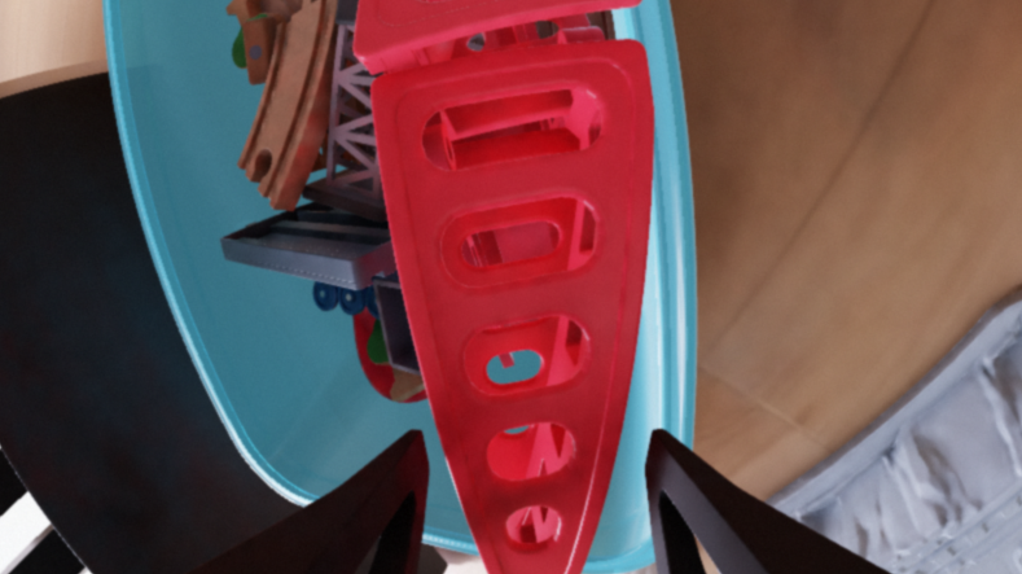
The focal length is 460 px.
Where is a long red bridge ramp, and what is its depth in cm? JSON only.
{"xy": [536, 516], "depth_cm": 12.2}
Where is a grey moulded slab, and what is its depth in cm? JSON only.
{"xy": [921, 464], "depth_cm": 19.0}
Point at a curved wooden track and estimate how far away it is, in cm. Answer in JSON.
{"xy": [283, 179], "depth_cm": 16.2}
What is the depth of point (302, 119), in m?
0.155
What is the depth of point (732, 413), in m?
0.265
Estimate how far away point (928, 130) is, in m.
0.154
